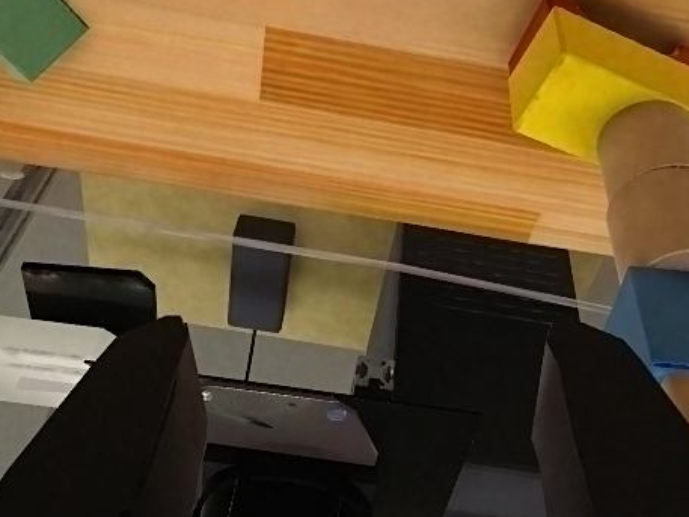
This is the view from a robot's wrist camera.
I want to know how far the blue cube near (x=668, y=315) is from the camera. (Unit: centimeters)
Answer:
16.8 cm.
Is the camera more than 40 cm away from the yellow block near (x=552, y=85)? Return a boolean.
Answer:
False
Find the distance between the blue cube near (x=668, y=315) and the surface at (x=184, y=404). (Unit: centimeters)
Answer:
10.5 cm.
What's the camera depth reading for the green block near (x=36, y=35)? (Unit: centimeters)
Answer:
27.8 cm.
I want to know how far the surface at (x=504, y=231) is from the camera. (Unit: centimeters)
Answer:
33.3 cm.
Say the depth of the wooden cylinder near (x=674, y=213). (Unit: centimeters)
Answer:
18.4 cm.
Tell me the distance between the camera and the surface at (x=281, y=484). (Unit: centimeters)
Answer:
39.1 cm.
